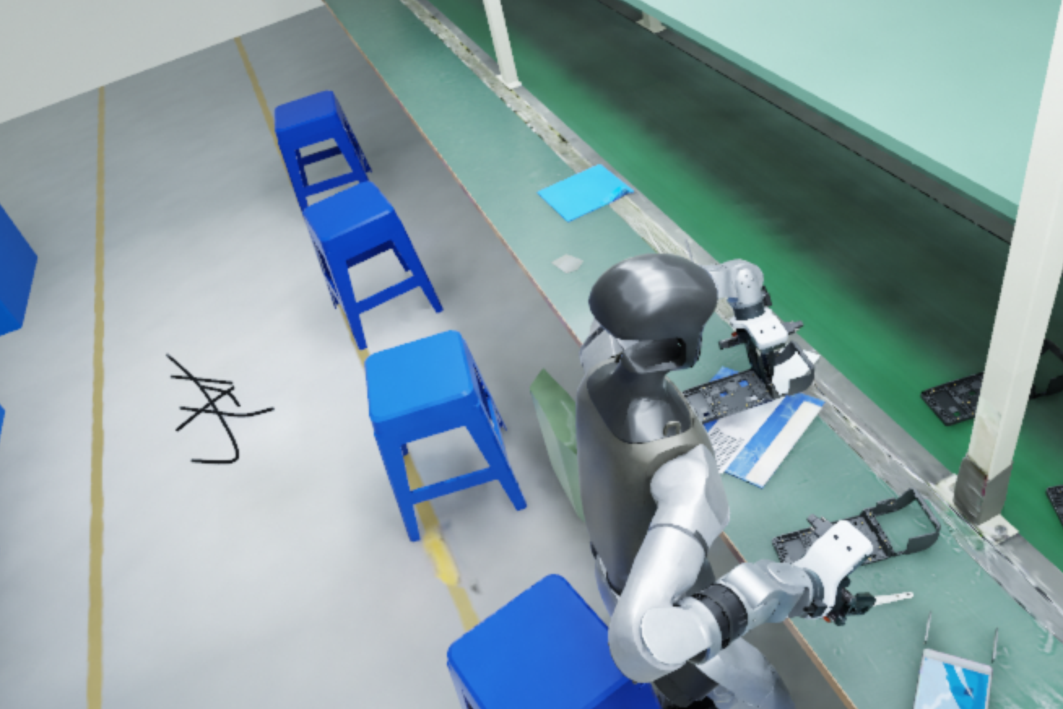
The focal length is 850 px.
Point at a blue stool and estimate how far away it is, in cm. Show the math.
Position in the image: (428, 366)
Opposite edges: (412, 341), (458, 490)
Apparent size = √((458 − 412)² + (490 − 341)²) = 156 px
Physical size ≈ 41.7 cm
Distance from the camera = focal length × physical size ÷ apparent size = 850 × 41.7 ÷ 156 = 227.2 cm
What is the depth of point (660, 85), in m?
2.394
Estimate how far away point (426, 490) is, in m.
2.254
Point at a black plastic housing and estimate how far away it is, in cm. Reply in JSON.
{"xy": [699, 399], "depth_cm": 144.0}
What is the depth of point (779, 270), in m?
1.703
